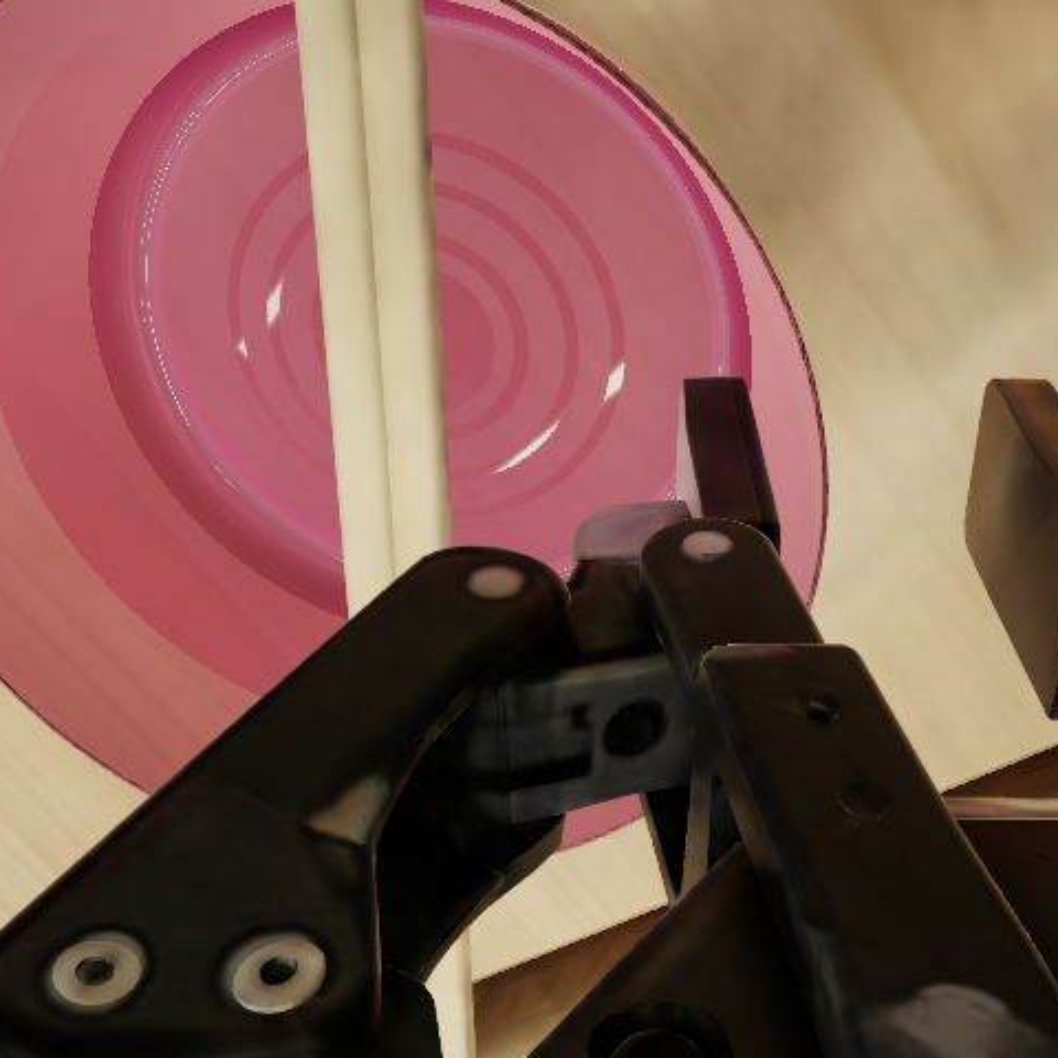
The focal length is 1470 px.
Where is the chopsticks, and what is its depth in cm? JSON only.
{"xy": [380, 122], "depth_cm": 14.4}
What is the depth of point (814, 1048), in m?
0.081
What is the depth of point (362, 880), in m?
0.090
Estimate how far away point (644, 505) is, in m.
0.144
